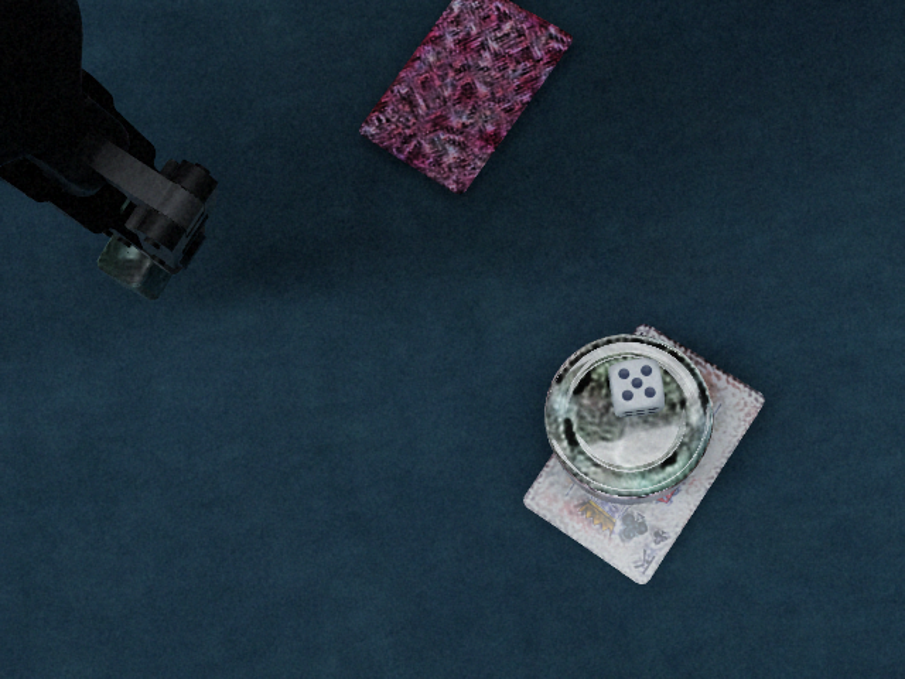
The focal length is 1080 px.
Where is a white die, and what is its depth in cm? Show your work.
Pixel: (644, 378)
Edge pixels: (632, 359), (641, 415)
Size in the image = sqrt((641 - 632)**2 + (415 - 359)**2) = 57 px
Real size ~ 2.0 cm
Distance = focal length * real size / size in the image = 1080 * 2.0 / 57 = 37.9 cm
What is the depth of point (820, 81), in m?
0.445
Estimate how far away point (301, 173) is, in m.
0.466
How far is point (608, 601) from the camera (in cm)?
40.5
